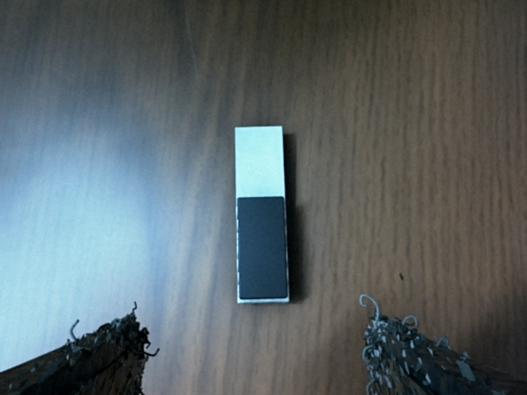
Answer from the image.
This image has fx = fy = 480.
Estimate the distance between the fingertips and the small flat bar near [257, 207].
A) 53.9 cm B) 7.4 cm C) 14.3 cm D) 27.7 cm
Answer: B
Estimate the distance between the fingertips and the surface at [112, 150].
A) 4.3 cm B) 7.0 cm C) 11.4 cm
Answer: C
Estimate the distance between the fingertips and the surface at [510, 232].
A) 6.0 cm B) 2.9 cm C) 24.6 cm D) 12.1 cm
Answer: D
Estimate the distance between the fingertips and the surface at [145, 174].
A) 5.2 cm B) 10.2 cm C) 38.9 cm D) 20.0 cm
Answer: B
